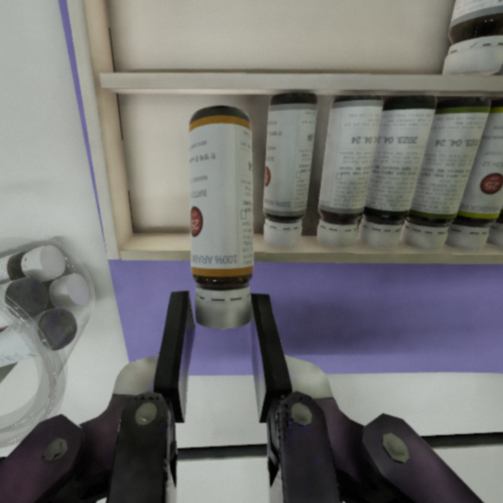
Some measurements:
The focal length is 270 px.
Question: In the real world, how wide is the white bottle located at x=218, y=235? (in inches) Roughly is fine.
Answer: 1 inch

